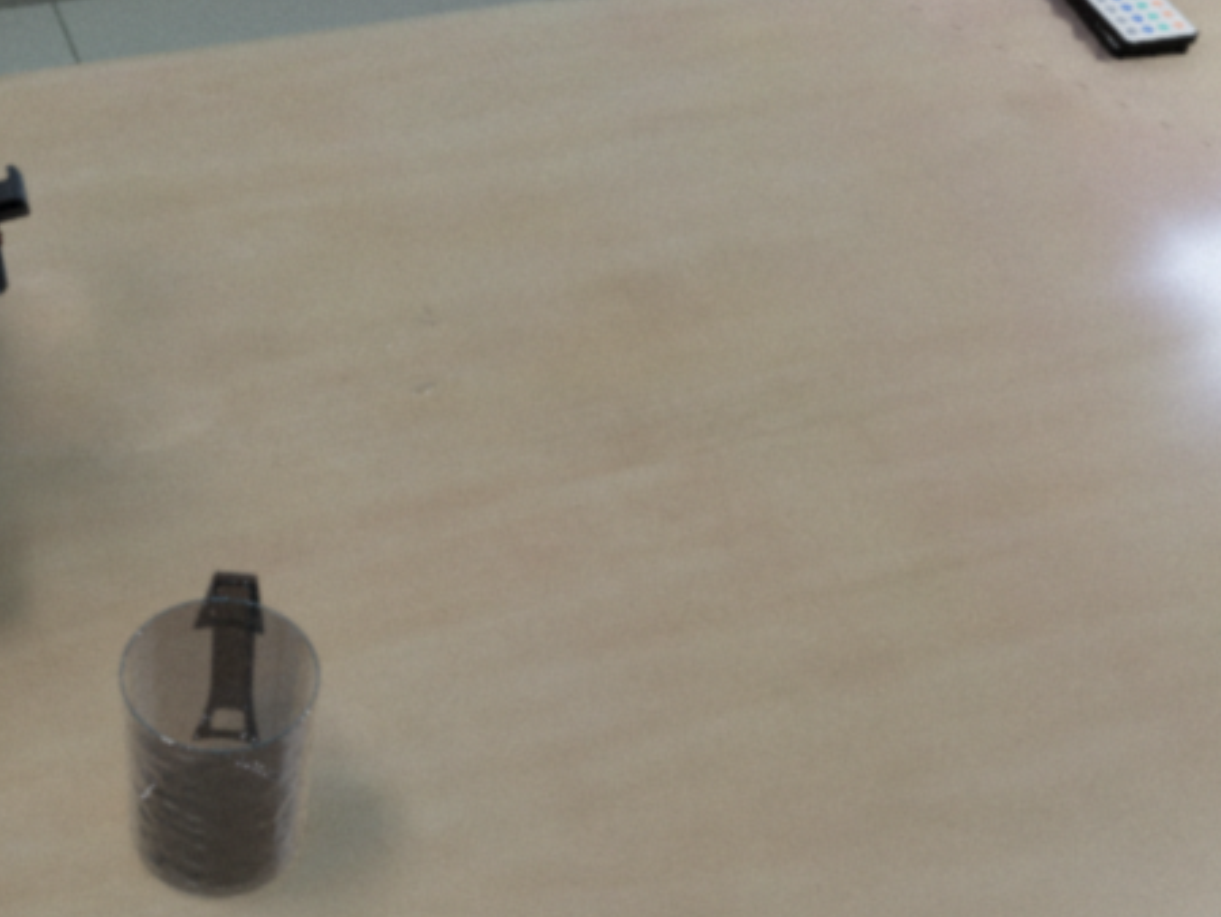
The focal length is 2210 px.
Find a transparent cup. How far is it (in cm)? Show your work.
Position in the image: (204, 682)
Edges: (219, 570), (219, 897)
Size in pixels = 897 - 570 = 327 px
Real size: about 13.0 cm
Depth = focal length * real size / size in pixels = 2210 * 13.0 / 327 = 87.9 cm
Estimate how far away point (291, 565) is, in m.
1.02
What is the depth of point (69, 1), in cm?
269.0
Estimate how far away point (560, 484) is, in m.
1.07
